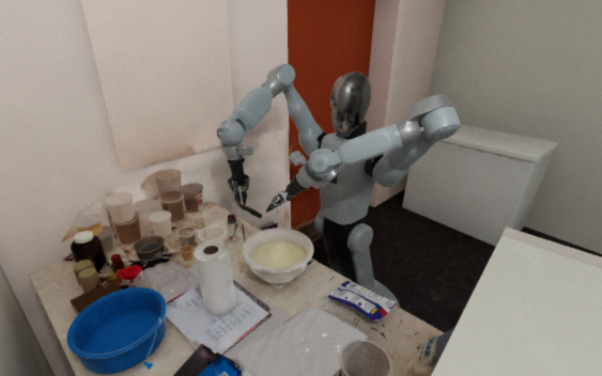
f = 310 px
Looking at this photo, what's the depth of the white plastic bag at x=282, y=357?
~82.8 cm
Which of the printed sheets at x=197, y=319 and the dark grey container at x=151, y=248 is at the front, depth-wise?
the printed sheets
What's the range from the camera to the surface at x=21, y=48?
~104.0 cm
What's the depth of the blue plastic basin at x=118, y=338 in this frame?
~91.3 cm
